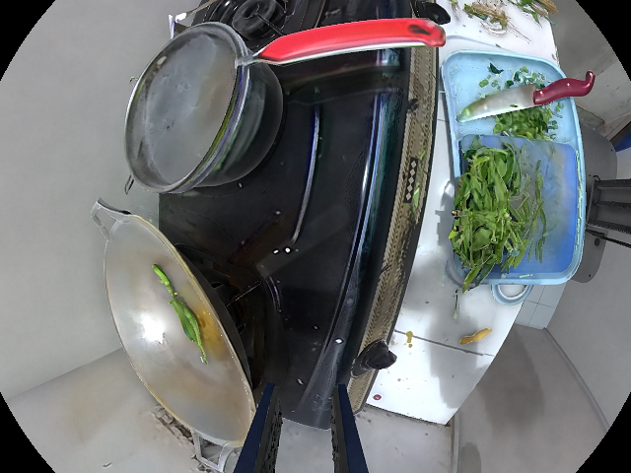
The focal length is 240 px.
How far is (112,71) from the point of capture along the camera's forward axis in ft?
0.706

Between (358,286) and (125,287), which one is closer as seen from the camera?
(358,286)

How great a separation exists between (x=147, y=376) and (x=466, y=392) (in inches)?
20.39

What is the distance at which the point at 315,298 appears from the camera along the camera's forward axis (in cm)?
23.0

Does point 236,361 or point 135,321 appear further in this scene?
point 135,321

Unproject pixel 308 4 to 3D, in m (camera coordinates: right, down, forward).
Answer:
(-0.008, -0.253, 0.178)

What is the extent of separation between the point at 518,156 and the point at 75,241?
623 mm

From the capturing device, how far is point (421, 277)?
0.301 metres

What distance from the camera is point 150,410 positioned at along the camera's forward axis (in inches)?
9.74

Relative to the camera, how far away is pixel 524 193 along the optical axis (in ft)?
0.665

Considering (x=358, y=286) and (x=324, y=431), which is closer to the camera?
(x=358, y=286)

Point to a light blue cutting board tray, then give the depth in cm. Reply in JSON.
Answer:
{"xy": [466, 78], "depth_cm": 22.6}

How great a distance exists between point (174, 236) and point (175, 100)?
0.194 m

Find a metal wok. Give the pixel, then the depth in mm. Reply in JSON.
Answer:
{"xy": [142, 333], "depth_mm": 293}

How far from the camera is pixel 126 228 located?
0.708 feet

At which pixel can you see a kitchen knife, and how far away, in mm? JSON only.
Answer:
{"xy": [515, 94], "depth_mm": 191}

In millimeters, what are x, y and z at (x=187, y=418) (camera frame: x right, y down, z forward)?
(-185, 263, 246)

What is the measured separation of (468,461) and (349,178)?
58.5 cm

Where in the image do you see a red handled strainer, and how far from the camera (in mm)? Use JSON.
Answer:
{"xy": [174, 112], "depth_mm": 203}

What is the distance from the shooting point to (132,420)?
21.5 centimetres

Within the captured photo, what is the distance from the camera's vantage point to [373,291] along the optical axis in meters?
0.223
